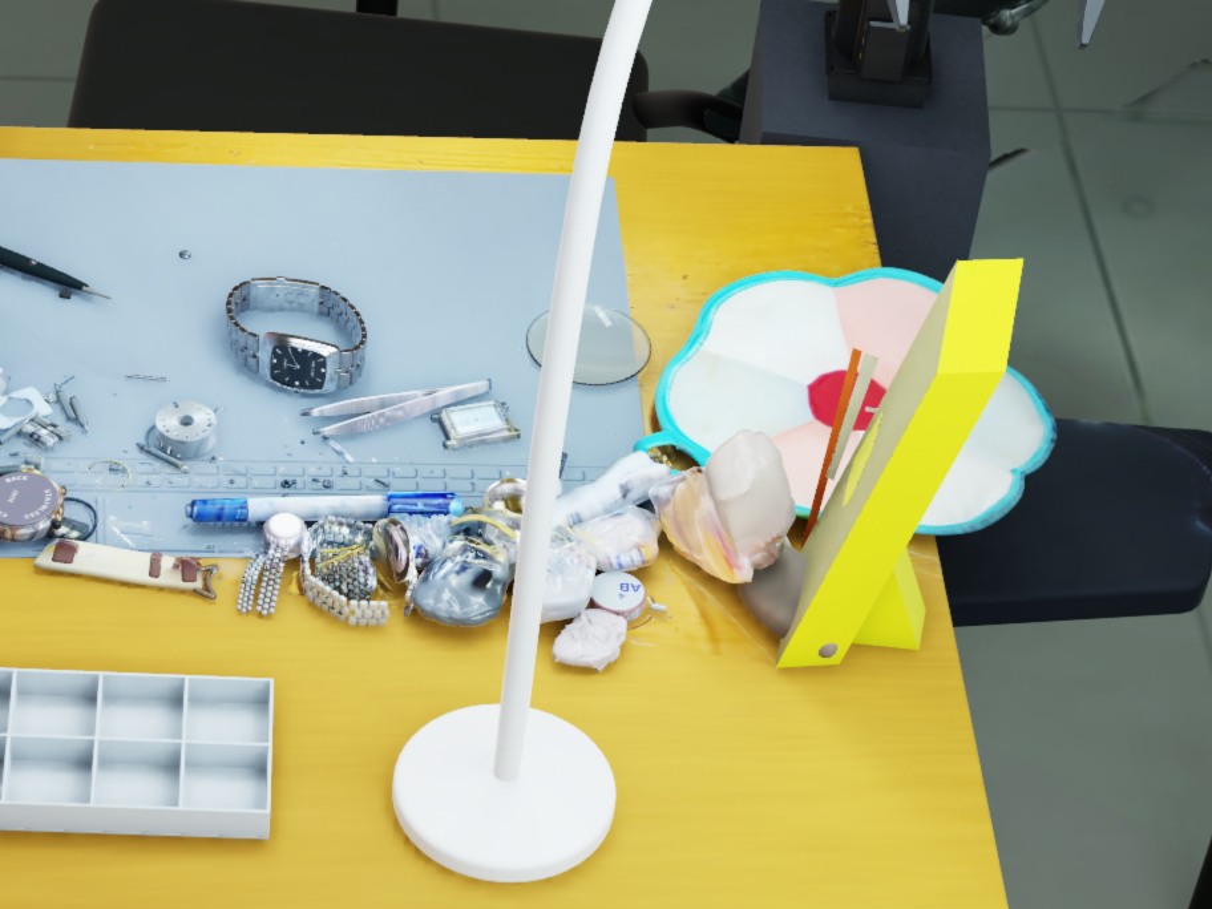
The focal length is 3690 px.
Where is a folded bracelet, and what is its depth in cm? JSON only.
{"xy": [367, 573], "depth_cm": 191.2}
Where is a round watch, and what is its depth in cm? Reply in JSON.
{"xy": [44, 506], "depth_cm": 190.8}
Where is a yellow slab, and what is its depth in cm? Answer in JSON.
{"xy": [932, 402], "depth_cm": 176.4}
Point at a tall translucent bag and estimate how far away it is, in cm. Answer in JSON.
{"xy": [743, 481], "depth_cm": 185.1}
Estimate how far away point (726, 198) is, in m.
2.178
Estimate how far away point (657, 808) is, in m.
1.833
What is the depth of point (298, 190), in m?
2.135
